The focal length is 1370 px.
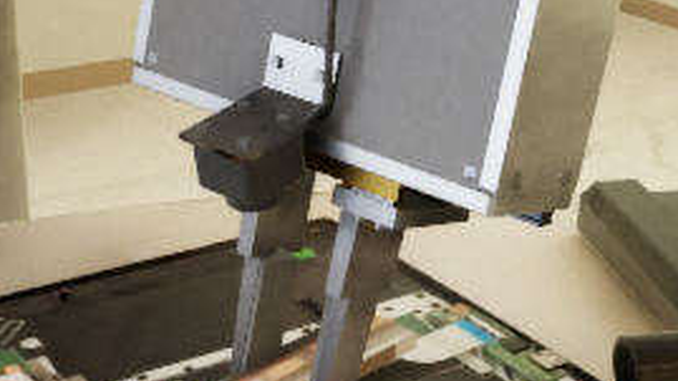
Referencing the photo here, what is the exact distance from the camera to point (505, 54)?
364 mm

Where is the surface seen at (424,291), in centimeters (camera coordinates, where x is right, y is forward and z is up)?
(4.0, 63.4, -4.7)

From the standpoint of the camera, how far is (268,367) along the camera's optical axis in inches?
17.94

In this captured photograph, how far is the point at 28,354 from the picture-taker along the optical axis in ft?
1.877

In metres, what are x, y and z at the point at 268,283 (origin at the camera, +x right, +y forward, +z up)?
(-0.023, 0.449, -0.030)

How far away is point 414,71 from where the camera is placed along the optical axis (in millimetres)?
384

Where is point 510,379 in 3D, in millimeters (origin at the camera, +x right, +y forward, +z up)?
(70, 557, -78)

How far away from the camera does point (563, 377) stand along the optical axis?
1.805 ft

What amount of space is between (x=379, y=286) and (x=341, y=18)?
0.087 meters

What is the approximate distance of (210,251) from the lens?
670mm

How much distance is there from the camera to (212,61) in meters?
0.436

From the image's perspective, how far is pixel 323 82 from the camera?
396 millimetres

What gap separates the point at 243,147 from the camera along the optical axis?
1.271ft
